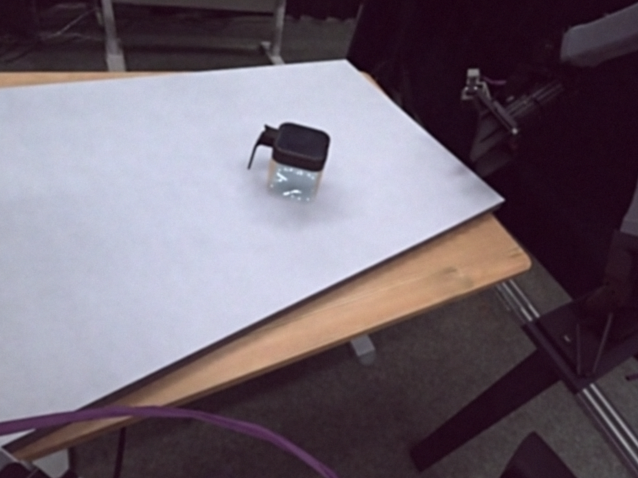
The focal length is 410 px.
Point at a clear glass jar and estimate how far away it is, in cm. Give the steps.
Location: (301, 144)
Opposite edges: (277, 198), (298, 124)
Size in the image = √((298 − 277)² + (198 − 124)²) = 77 px
True size ≈ 11.1 cm
Distance = focal length × true size / size in the image = 410 × 11.1 / 77 = 59.1 cm
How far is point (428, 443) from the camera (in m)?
0.954
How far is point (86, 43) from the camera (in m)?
1.922
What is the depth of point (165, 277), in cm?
47.0
